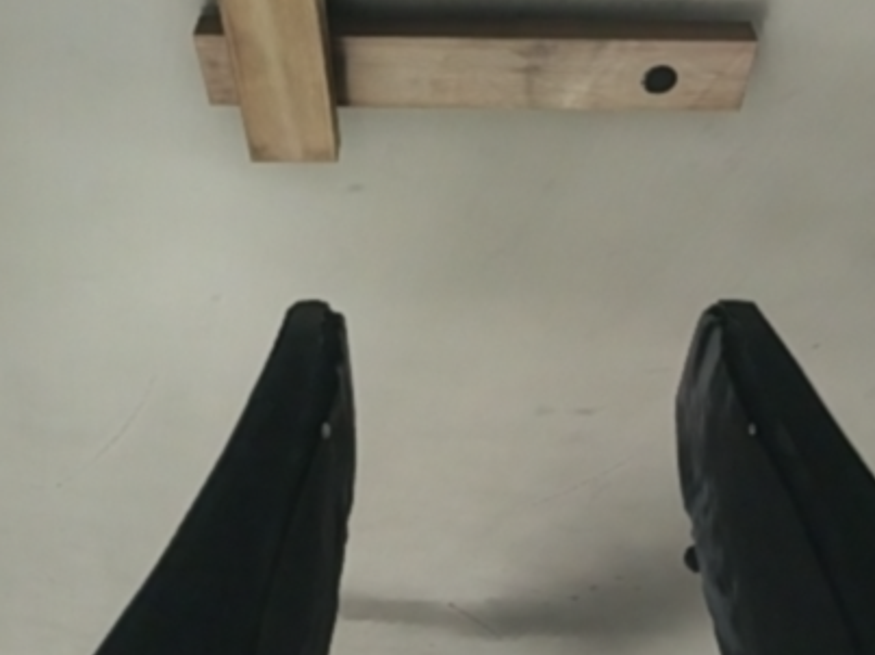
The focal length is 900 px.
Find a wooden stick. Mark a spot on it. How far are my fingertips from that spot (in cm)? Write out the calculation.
Where the fingertips would meet: pixel (518, 344), depth ≈ 10.5 cm
Wooden stick: pixel (602, 66), depth ≈ 17.8 cm
Forward = object depth − fingertip depth = 17.8 − 10.5 = 7.3 cm
Right of the fingertips ≈ 2.2 cm
Down from the fingertips ≈ -4.3 cm
Distance = √(forward² + right² + down²) = √(7.3² + 2.2² + (-4.3)²) = 8.8 cm
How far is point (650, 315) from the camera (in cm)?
24.4
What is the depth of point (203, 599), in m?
0.07
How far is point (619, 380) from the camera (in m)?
0.27
